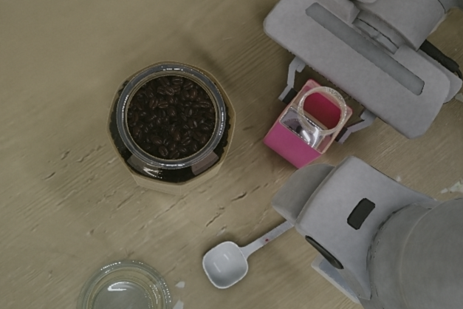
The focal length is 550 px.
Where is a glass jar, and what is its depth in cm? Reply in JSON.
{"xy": [134, 143], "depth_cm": 46.8}
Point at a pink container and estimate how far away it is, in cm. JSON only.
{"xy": [327, 107], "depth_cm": 58.0}
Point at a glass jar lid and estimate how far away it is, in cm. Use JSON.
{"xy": [112, 301], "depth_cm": 53.2}
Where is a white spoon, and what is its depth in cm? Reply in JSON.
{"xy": [216, 262], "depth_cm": 59.3}
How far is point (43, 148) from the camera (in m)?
0.594
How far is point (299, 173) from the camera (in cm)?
42.8
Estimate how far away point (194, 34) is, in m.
0.641
